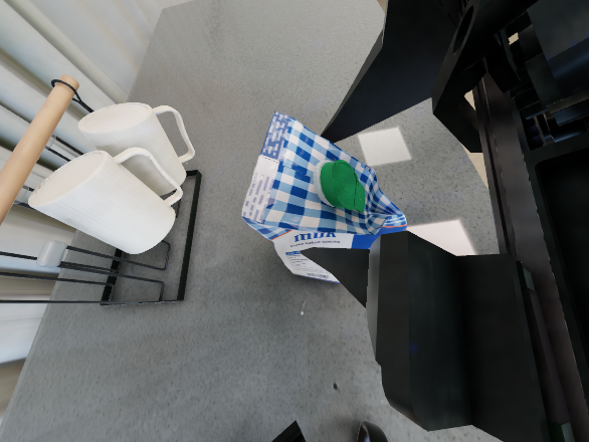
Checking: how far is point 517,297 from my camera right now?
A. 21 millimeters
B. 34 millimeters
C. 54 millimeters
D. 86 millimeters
B

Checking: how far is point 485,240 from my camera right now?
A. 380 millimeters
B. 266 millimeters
B

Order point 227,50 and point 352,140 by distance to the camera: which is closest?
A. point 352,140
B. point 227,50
A

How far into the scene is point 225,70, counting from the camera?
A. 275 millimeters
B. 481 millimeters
B

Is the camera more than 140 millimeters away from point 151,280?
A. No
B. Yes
B

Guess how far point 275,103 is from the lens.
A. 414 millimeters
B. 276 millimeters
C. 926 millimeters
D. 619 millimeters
A

